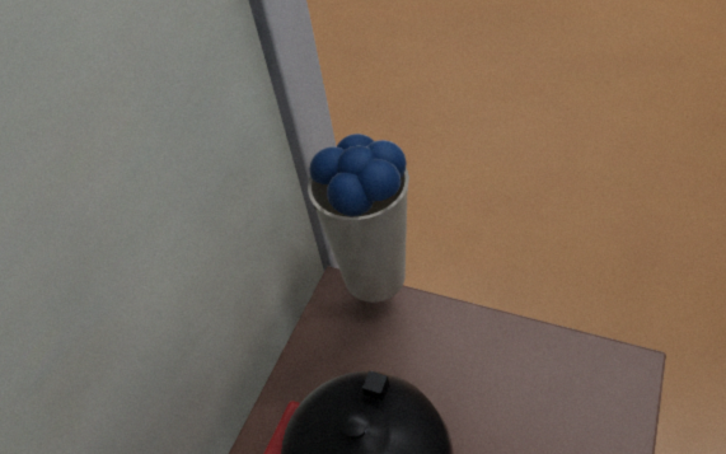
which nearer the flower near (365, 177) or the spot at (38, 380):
spot at (38, 380)
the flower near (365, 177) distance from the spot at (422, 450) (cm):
16.6
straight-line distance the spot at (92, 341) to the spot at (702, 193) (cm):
128.6
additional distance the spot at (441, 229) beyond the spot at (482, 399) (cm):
85.7
